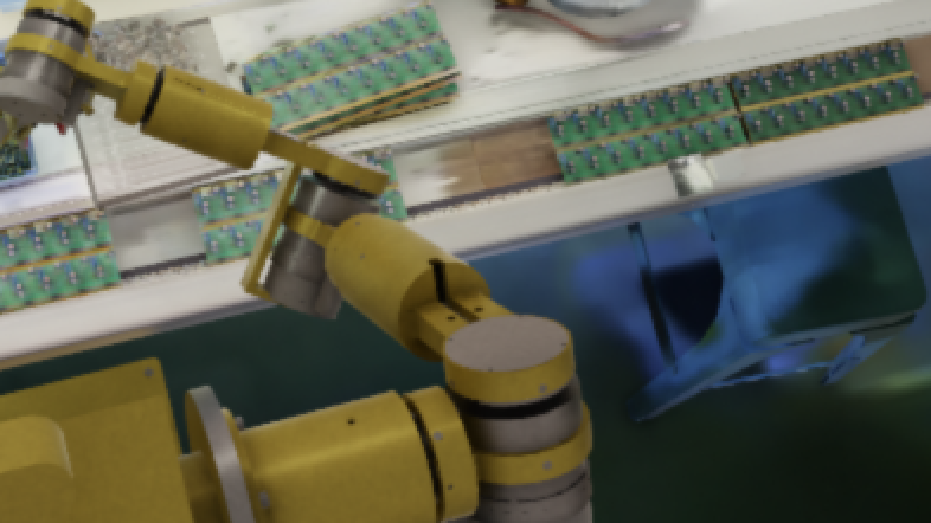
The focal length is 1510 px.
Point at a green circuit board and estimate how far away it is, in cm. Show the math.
Pixel: (576, 133)
Edges: (638, 95), (654, 167)
Size in the image = √((654 - 638)² + (167 - 95)²) = 74 px
Actual size ≈ 9.3 cm
Depth = focal length × actual size / size in the image = 1510 × 9.3 / 74 = 189.8 cm
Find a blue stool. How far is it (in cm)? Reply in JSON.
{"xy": [771, 254], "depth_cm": 214.9}
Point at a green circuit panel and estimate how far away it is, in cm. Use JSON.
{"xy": [43, 280], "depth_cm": 169.2}
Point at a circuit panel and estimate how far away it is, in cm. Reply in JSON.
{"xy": [425, 86], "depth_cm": 179.5}
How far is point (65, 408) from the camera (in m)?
2.11
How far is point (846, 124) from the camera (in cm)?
189.9
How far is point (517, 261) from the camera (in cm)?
255.5
